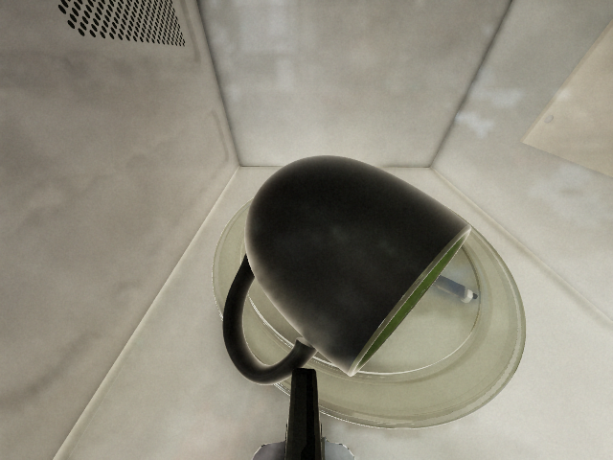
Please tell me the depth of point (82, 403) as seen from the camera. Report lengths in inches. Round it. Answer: It's about 4 in away.
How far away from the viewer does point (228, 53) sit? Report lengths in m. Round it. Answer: Around 0.23 m.
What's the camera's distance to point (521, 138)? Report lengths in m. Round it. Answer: Roughly 0.19 m.
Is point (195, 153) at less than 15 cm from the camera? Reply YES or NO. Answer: NO
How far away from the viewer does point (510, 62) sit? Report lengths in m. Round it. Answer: Maybe 0.20 m.
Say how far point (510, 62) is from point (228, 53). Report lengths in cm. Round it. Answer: roughly 33 cm
